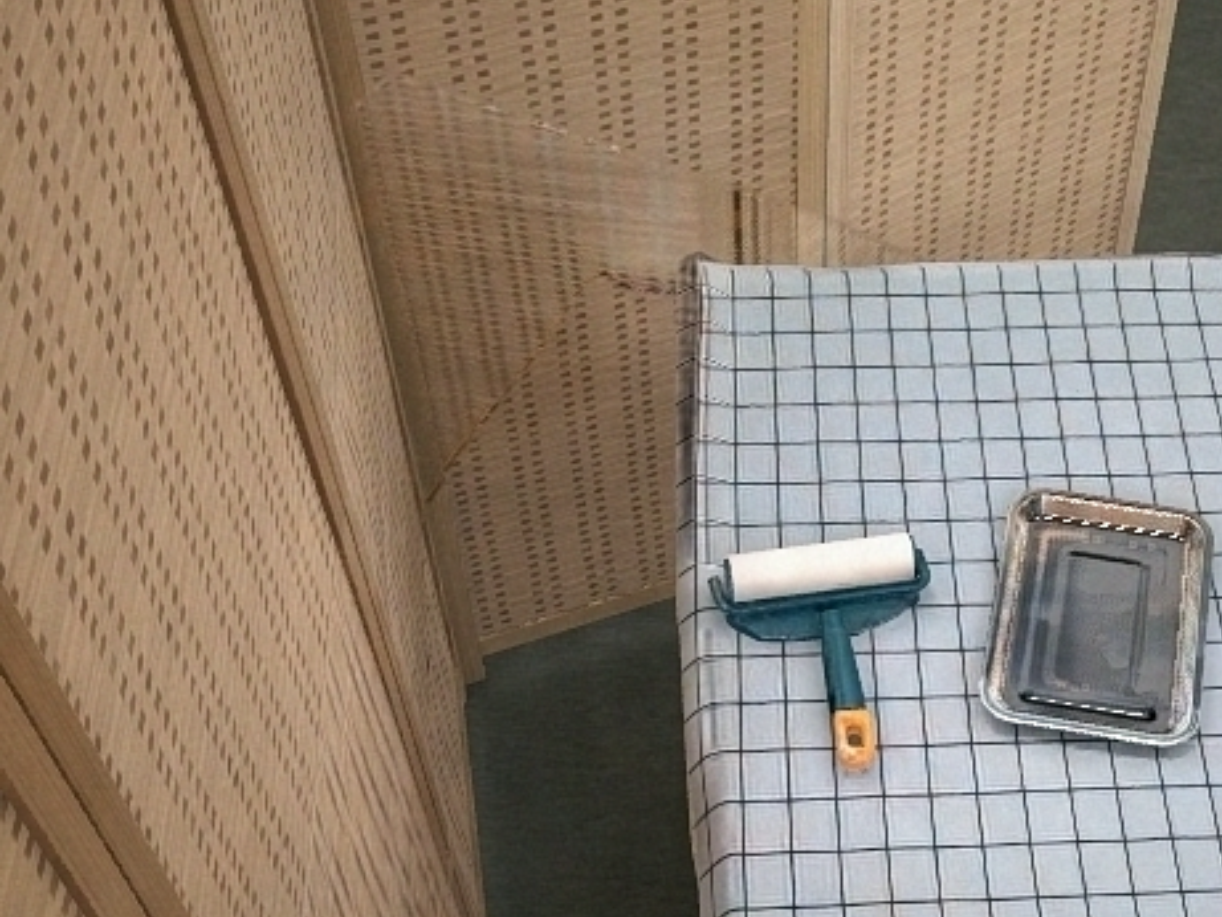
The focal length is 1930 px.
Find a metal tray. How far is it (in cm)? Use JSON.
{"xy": [1093, 658], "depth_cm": 165.1}
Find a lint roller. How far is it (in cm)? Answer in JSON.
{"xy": [793, 610], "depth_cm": 165.6}
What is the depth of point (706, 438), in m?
1.78
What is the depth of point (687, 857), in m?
2.36
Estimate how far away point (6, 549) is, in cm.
80.9
